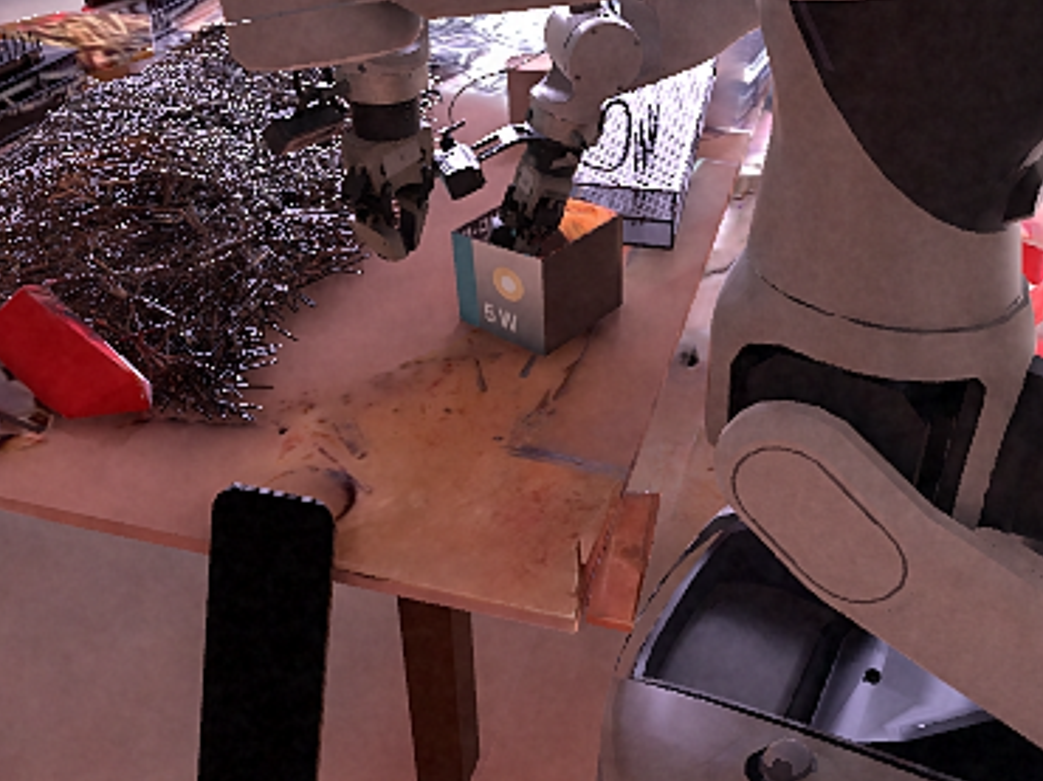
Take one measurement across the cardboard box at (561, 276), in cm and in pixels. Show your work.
Physical size ≈ 18.2 cm
Endpoints: (457, 285), (622, 272)
Apparent size = √((622 − 457)² + (285 − 272)²) = 166 px
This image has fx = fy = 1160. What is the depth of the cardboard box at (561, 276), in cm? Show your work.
Depth = focal length × physical size / apparent size = 1160 × 18.2 / 166 = 127.2 cm
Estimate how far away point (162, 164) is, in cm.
128.6
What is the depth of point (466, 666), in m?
1.29
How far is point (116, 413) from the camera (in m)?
1.12
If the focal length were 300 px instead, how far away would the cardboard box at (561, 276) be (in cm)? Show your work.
Depth = focal length × physical size / apparent size = 300 × 18.2 / 166 = 32.9 cm
